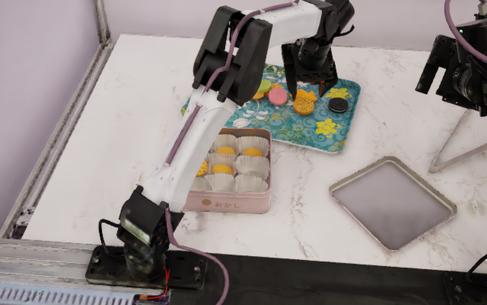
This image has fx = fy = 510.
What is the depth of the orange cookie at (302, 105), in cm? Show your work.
Physical size: about 4.8 cm
Edge pixels: (293, 102), (313, 109)
Size in pixels = sqrt((313 - 293)^2 + (109 - 102)^2) = 21 px
Depth = focal length * physical size / size in pixels = 510 * 4.8 / 21 = 116.6 cm
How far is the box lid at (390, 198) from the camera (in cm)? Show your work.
Physical size: about 18.5 cm
Edge pixels: (361, 169), (426, 234)
Size in pixels = sqrt((426 - 361)^2 + (234 - 169)^2) = 92 px
Depth = focal length * physical size / size in pixels = 510 * 18.5 / 92 = 102.6 cm
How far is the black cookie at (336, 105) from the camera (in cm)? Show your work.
Physical size: about 4.7 cm
Edge pixels: (328, 105), (348, 105)
Size in pixels = 348 - 328 = 20 px
Depth = focal length * physical size / size in pixels = 510 * 4.7 / 20 = 119.8 cm
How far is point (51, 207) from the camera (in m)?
0.971
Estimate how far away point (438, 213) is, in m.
0.974
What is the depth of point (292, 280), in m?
0.862
